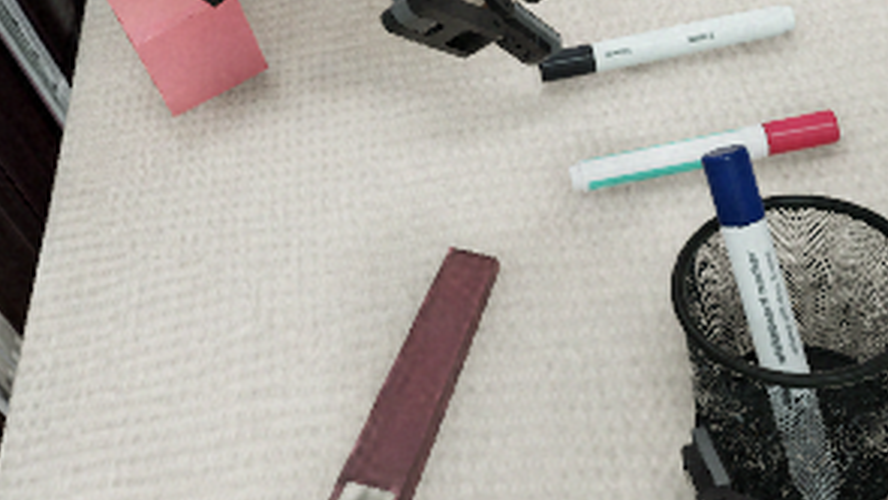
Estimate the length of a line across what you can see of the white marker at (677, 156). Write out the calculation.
Real size: about 9.9 cm
Opposite edges: (572, 178), (767, 139)
Size in the image = sqrt((767 - 572)^2 + (178 - 139)^2) = 199 px
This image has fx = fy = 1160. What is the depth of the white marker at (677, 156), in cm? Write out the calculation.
Depth = focal length * real size / size in the image = 1160 * 9.9 / 199 = 57.7 cm
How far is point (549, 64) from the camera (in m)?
0.66
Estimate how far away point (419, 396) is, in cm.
55.0
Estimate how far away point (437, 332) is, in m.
0.57
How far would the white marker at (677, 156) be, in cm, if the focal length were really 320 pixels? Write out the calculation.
Depth = focal length * real size / size in the image = 320 * 9.9 / 199 = 15.9 cm
